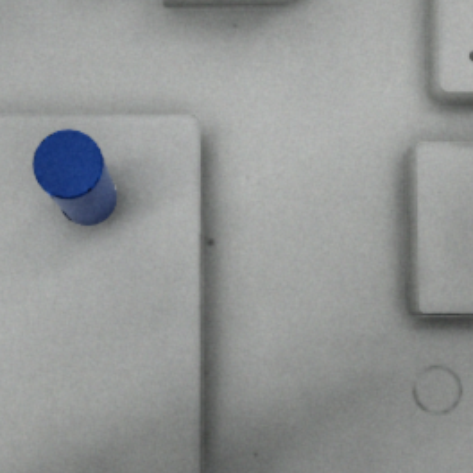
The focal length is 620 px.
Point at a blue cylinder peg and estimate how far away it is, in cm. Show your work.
Location: (81, 181)
Edges: (53, 200), (101, 152)
Apparent size = sqrt((101 - 53)^2 + (200 - 152)^2) = 68 px
Real size ≈ 1.6 cm
Depth = focal length * real size / apparent size = 620 * 1.6 / 68 = 14.6 cm
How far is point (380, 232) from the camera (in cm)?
19.1
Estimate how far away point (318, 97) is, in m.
0.19
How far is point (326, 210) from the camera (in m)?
0.19
